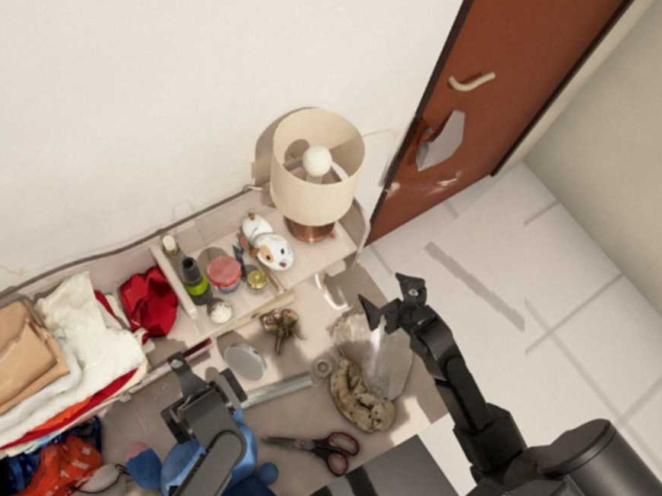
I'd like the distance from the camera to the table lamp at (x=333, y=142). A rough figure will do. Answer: 38 in
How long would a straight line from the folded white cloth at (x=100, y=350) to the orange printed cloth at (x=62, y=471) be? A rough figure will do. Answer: 11 in
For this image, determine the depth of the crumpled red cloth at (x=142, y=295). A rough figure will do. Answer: 38 in
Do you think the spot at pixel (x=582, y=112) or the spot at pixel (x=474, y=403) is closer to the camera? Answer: the spot at pixel (x=474, y=403)
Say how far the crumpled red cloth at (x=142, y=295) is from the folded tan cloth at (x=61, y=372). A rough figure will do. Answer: 9 in
